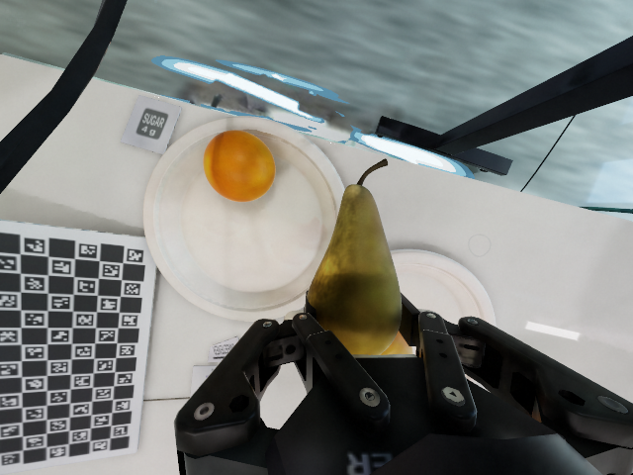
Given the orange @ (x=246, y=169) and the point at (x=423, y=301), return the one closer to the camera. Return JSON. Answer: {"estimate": "orange @ (x=246, y=169)"}
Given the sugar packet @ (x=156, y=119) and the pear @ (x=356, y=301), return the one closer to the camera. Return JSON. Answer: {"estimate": "pear"}
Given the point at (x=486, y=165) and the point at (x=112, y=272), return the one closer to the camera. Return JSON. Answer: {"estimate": "point at (x=112, y=272)"}
